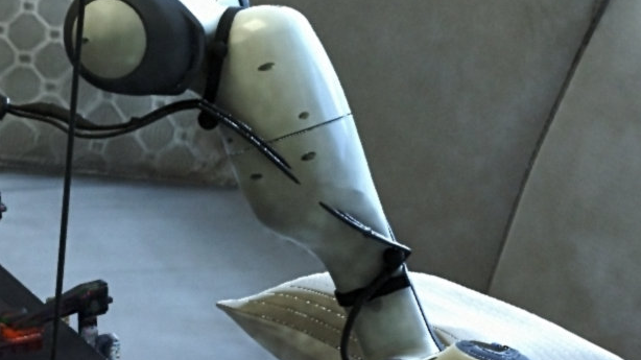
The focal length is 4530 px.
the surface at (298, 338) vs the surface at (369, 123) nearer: The surface at (298, 338)
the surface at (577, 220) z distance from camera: 4.7 m
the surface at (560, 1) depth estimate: 4.9 m
